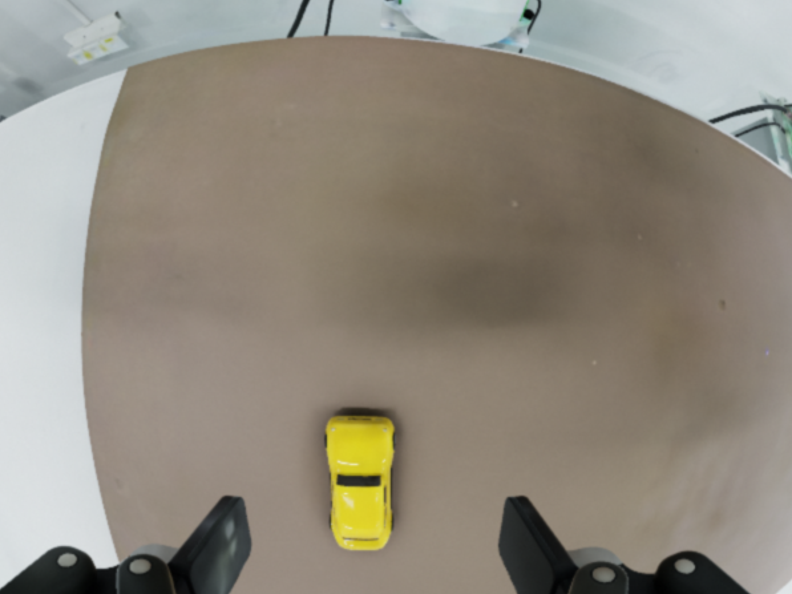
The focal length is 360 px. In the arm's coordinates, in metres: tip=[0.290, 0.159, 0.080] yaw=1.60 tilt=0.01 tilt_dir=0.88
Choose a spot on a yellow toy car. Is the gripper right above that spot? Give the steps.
Yellow toy car: pixel (348, 457)
Spot straight below the gripper: (378, 399)
Offset right in the picture ≈ -0.019 m
Offset up in the picture ≈ -0.032 m
Picture right, in the arm's axes = (cos(yaw), sin(yaw)) = (cos(1.60), sin(1.60)) = (-0.029, 1.000)
Picture up, in the arm's axes = (-sin(yaw), cos(yaw)) = (-1.000, -0.029)
Move = offset right × picture right + offset up × picture up = -0.019 × (-0.029, 1.000) + (-0.032) × (-1.000, -0.029) = (0.033, -0.018) m
New position = tip + move = (0.290, 0.159) + (0.033, -0.018) = (0.323, 0.141) m
Length of the move = √(0.033² + (-0.018)²) = 0.038 m
Lined up (within 0.02 m)? 0.038 ≥ 0.02, so no
